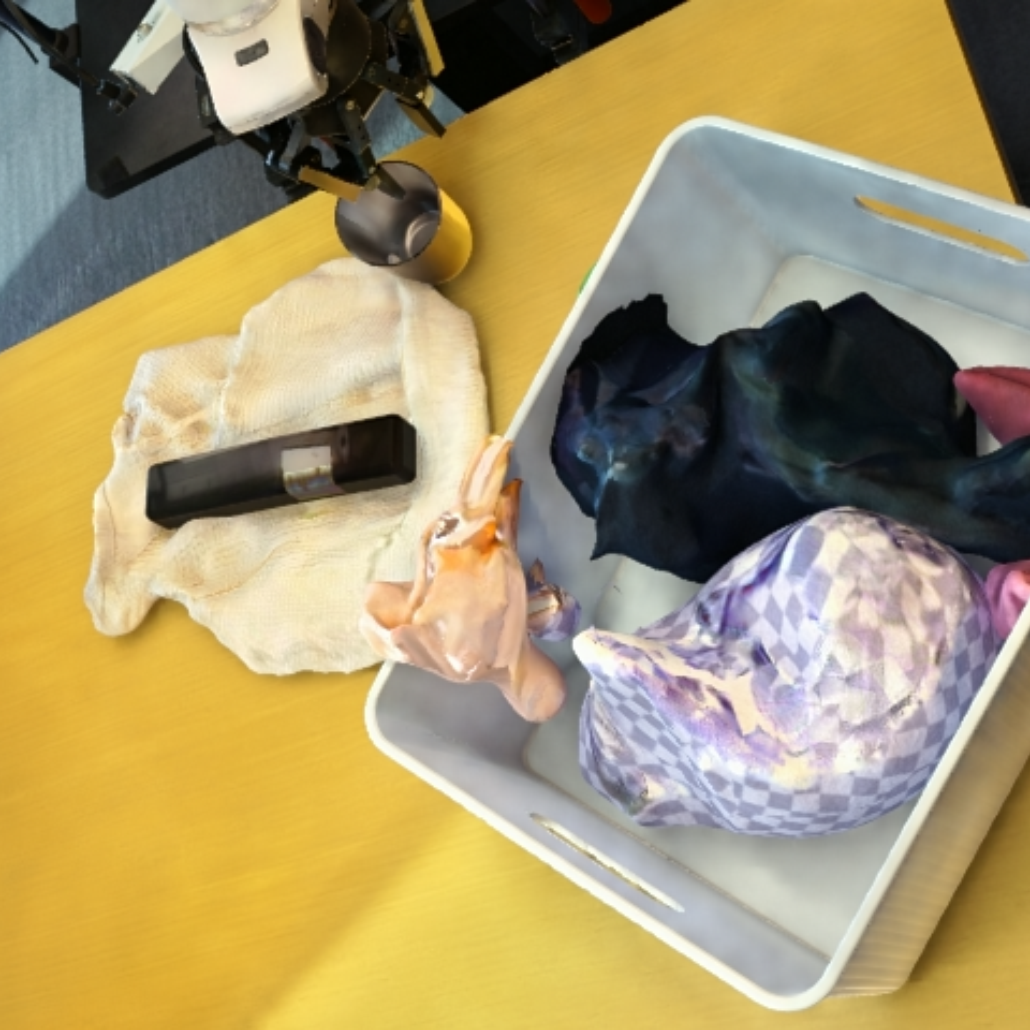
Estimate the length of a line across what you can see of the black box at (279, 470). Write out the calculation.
True size ≈ 4.8 cm
Opposite edges: (273, 438), (287, 506)
Size in pixels = √((287 - 273)² + (506 - 438)²) = 69 px
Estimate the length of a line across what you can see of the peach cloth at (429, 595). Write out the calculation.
True size ≈ 9.1 cm
Opposite edges: (360, 610), (523, 576)
Size in pixels = √((523 - 360)² + (610 - 576)²) = 167 px
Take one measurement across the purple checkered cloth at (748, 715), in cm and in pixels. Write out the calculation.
True size ≈ 24.2 cm
Opposite edges: (598, 793), (986, 592)
Size in pixels = √((986 - 598)² + (793 - 592)²) = 437 px
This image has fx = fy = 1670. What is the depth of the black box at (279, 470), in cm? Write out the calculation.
Depth = focal length · true size / size in pixels = 1670 · 4.8 / 69 = 116.2 cm
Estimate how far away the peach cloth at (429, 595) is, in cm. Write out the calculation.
Depth = focal length · true size / size in pixels = 1670 · 9.1 / 167 = 91.0 cm
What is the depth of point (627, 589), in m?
1.026
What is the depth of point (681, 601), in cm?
100.4
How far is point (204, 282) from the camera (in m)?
1.299
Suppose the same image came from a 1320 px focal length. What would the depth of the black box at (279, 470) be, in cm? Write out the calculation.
Depth = focal length · true size / size in pixels = 1320 · 4.8 / 69 = 91.8 cm
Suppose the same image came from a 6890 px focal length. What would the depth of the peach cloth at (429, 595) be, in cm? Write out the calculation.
Depth = focal length · true size / size in pixels = 6890 · 9.1 / 167 = 375.4 cm
